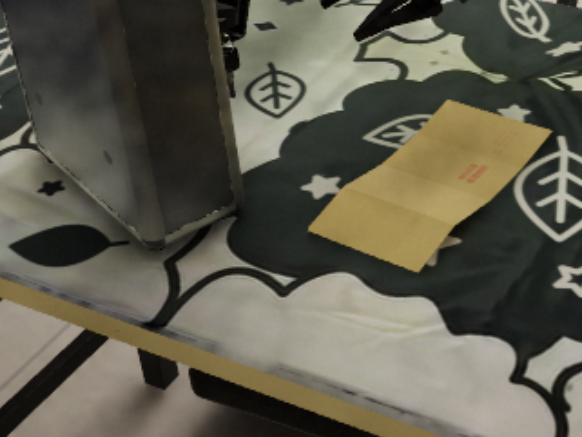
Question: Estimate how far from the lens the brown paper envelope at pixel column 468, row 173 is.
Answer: Approximately 1.08 metres.

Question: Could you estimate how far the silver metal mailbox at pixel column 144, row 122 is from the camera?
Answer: 0.96 metres from the camera.

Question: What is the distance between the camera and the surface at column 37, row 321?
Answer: Approximately 2.15 metres.

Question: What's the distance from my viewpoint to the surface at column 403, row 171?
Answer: Estimated at 1.09 metres.

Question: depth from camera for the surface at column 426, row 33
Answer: Estimated at 1.29 metres.

